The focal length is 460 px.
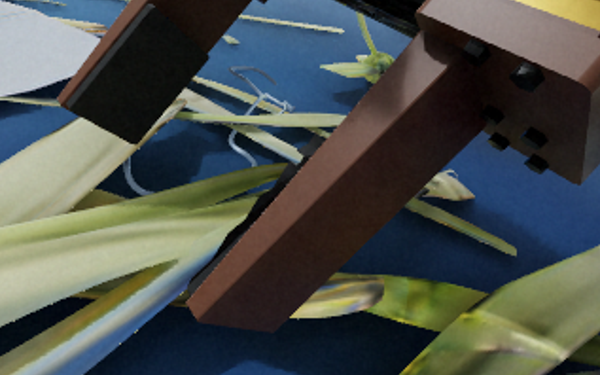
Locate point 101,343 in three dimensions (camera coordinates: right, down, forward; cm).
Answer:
(-4.3, 3.3, 9.9)

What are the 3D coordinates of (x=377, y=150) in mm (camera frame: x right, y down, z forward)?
(12, -6, 75)

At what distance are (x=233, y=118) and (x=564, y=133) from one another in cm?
15.6

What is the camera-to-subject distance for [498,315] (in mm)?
141

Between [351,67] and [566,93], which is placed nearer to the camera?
[566,93]

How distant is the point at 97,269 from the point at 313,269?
5.1 cm

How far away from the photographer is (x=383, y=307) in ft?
0.458

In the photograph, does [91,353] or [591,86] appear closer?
[591,86]

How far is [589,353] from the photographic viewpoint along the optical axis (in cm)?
14.5

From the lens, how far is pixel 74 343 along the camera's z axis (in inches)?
3.86

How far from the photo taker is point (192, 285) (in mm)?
80

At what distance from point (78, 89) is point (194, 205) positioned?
0.149ft

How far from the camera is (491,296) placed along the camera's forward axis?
147 mm

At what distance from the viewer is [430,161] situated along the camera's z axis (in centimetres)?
8.9

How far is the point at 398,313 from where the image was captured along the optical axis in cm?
14.0
